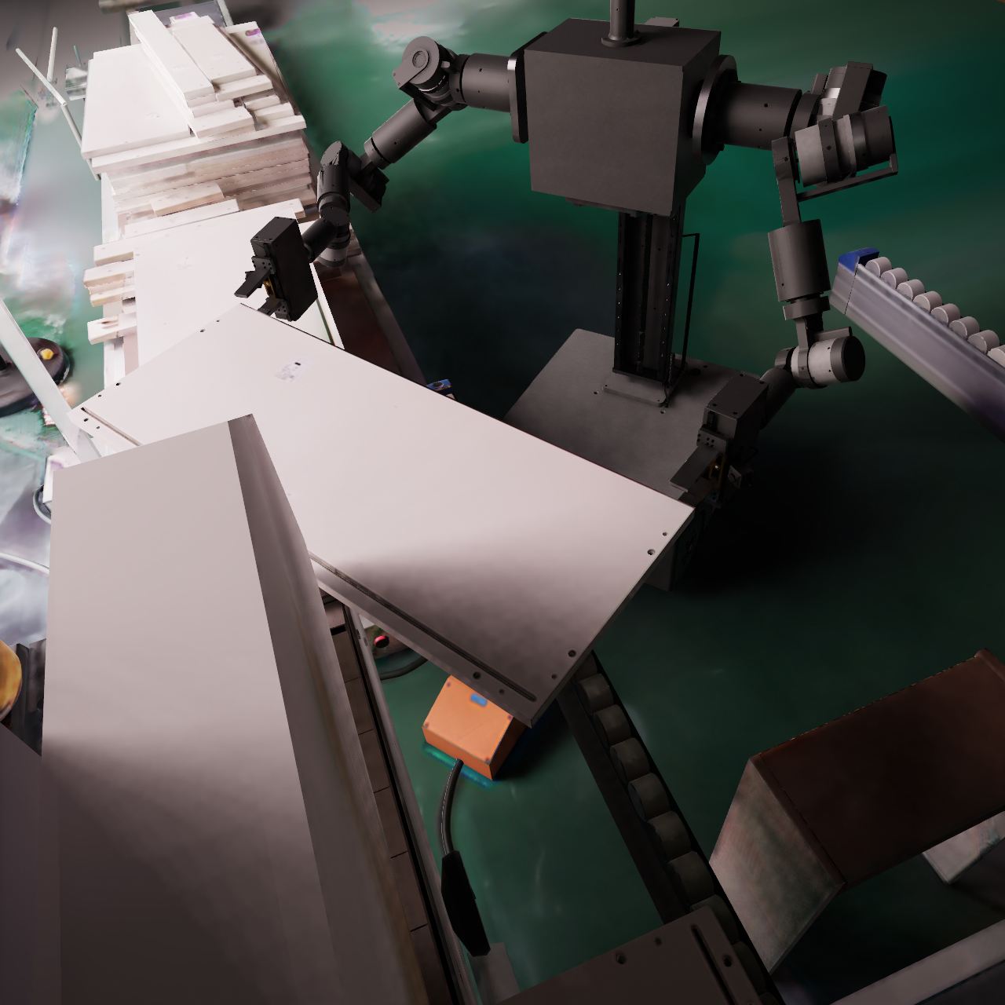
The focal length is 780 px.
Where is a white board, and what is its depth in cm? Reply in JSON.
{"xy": [212, 209], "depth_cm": 206.3}
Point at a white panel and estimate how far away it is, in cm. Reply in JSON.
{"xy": [402, 457], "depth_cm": 101.5}
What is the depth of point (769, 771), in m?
1.116
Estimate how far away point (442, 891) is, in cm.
86.6
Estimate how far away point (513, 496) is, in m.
0.952
